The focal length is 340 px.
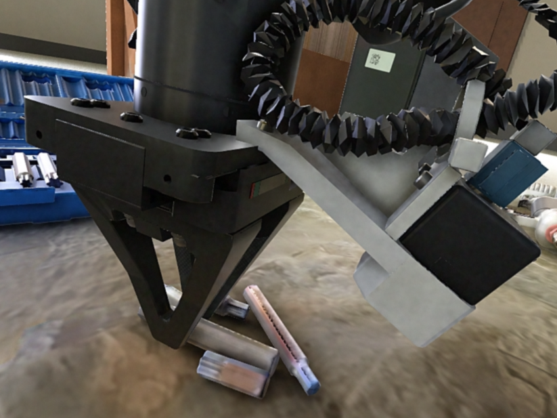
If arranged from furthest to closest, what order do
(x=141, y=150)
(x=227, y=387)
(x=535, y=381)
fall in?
(x=535, y=381)
(x=227, y=387)
(x=141, y=150)

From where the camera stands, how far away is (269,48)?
91 millimetres

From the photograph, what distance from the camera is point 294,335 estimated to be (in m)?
0.183

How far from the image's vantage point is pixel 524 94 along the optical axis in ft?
0.271

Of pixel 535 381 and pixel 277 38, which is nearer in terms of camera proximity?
pixel 277 38

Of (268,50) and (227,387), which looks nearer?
(268,50)

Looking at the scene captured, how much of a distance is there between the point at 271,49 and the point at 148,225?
0.227 feet

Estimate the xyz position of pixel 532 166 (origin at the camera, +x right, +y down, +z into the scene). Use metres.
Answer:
(0.071, -0.012, 0.091)

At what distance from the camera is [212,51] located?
0.326 ft

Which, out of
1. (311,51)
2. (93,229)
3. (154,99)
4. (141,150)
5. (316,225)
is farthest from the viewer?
(311,51)

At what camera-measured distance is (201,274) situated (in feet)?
0.394

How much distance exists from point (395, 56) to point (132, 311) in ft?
1.906

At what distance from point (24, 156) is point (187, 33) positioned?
0.914ft

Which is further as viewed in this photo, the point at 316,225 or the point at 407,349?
the point at 316,225

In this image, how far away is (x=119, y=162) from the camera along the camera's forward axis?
8.9 cm

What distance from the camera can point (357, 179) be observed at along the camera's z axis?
0.365ft

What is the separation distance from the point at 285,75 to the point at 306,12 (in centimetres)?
2.4

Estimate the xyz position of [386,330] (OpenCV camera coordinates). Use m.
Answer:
(0.065, 0.073, 0.201)

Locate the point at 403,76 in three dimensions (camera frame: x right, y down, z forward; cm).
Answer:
(21.6, -22.7, 57.7)

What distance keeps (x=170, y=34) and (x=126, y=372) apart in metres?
0.134

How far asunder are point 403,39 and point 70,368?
0.174 m

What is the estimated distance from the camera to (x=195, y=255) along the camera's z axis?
114mm

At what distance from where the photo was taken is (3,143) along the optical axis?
0.336 metres
